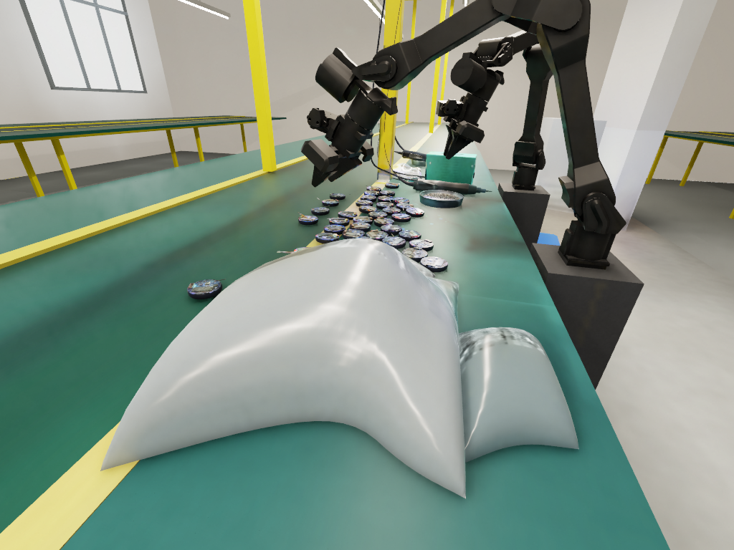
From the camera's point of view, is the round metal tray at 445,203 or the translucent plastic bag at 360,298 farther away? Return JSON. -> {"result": "round metal tray"}
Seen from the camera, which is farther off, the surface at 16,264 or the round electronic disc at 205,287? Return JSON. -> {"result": "surface at 16,264"}
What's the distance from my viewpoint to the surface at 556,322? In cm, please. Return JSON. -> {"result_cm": 42.1}
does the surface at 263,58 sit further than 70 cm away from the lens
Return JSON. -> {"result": true}
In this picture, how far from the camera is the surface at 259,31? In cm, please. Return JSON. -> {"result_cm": 109.3}
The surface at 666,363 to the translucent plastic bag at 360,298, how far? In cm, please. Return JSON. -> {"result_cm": 176.5}
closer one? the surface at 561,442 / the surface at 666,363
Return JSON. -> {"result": "surface at 561,442"}
